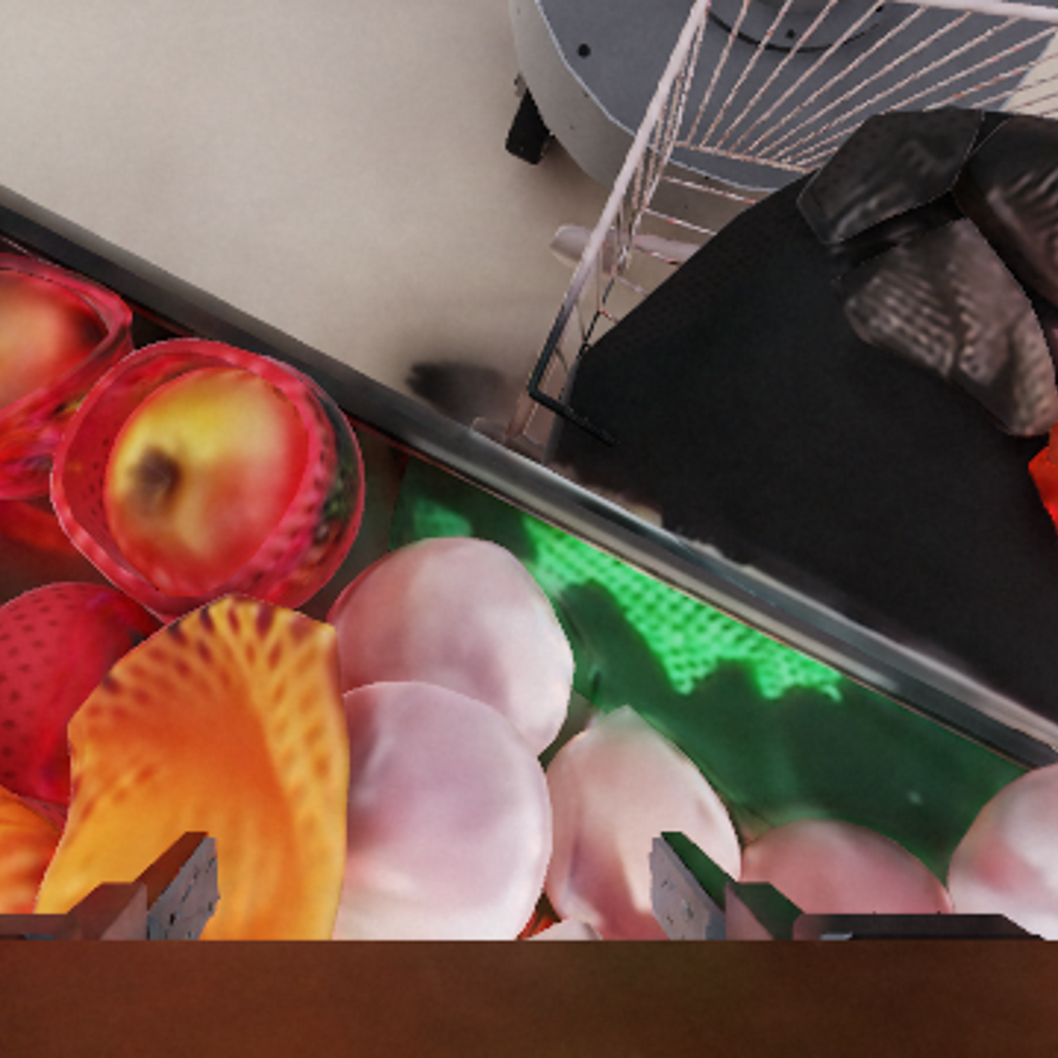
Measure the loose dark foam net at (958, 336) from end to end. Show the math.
Actual size: about 13.1 cm
Opposite edges: (891, 247), (1032, 434)
Size in the image = sqrt((1032 - 891)^2 + (434 - 247)^2) = 234 px
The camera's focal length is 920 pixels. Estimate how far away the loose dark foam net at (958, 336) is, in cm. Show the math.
Distance from the camera = focal length * actual size / size in the image = 920 * 13.1 / 234 = 51.5 cm
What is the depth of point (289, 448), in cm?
26.8
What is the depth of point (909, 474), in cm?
52.4
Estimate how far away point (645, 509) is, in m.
0.53
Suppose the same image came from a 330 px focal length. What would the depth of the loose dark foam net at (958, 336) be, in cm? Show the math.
Distance from the camera = focal length * actual size / size in the image = 330 * 13.1 / 234 = 18.5 cm
